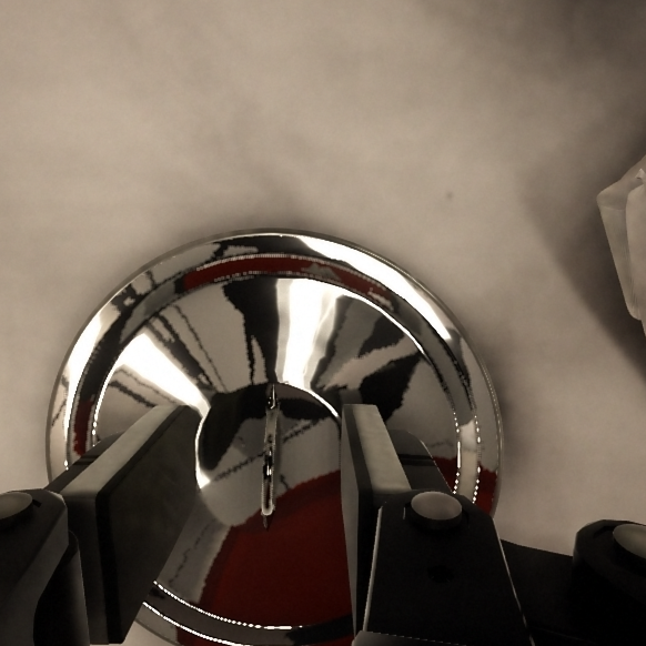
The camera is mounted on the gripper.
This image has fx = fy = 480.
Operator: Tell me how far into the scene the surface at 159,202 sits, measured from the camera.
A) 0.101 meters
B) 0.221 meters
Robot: A
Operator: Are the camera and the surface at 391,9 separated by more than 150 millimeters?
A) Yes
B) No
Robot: B
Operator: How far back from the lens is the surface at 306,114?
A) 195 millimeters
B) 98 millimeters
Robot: B
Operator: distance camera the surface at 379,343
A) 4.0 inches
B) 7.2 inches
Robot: A
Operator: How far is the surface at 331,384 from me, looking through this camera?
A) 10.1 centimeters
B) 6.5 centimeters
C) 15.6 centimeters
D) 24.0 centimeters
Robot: A
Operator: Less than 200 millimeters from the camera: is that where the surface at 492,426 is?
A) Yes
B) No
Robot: A
